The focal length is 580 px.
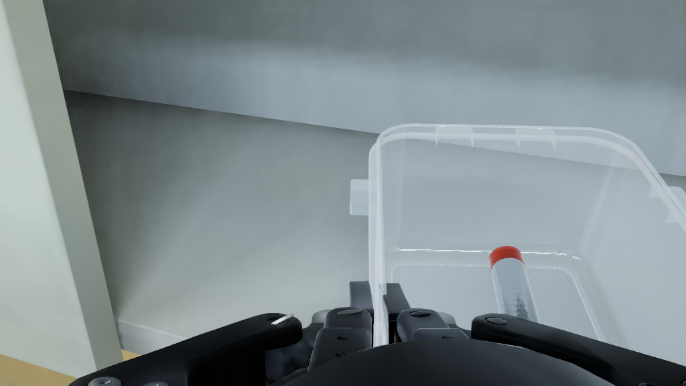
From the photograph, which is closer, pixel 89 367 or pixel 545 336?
pixel 545 336

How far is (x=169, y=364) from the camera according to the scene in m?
0.12

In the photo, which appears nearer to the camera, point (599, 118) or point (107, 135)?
point (599, 118)

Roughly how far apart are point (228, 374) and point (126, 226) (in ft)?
0.95

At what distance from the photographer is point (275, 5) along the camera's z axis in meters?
0.50

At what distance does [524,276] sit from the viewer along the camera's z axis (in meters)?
0.27

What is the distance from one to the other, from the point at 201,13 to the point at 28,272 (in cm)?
31.9

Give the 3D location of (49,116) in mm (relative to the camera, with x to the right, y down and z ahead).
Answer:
(-125, -32, 244)

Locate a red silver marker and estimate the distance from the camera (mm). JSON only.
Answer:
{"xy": [512, 294], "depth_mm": 260}

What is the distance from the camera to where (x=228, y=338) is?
0.435 ft

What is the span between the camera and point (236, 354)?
13.0 cm

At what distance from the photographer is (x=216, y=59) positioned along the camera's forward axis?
54.4 centimetres

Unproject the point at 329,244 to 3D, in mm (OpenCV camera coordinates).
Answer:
(-8, 34, 372)

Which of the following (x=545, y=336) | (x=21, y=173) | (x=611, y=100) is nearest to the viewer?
(x=545, y=336)

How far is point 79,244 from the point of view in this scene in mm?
274

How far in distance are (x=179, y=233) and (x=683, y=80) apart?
1.237ft

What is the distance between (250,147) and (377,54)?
0.14m

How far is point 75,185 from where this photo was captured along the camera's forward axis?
26.4cm
